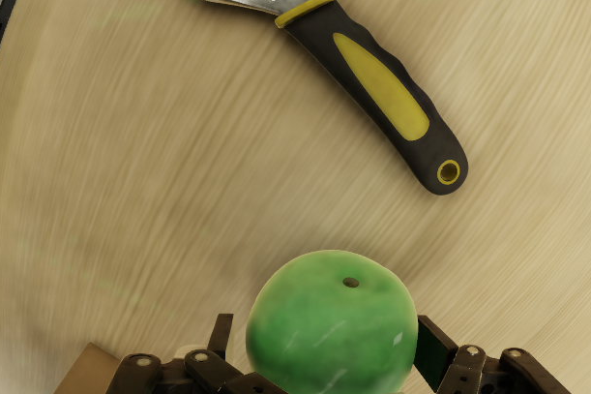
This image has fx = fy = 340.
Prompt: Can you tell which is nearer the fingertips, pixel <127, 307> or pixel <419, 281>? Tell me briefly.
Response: Nearer: pixel <419, 281>

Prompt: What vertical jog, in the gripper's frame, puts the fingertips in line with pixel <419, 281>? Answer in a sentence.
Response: You'd move 1.7 cm up.

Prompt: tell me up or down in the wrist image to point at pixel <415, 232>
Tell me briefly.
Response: Should be up.

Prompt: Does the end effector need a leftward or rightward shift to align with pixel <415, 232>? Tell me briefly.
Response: Right, I think.

